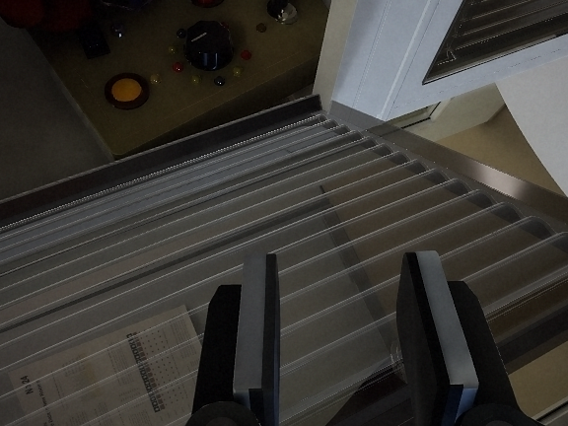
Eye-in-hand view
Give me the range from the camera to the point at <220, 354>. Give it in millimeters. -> 98 mm
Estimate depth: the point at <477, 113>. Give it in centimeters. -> 162.8 cm
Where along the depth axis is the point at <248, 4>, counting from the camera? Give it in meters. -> 0.320 m
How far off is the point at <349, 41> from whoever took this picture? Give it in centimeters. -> 24.1 cm
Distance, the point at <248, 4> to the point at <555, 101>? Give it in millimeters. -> 374 mm
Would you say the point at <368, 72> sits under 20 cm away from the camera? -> No
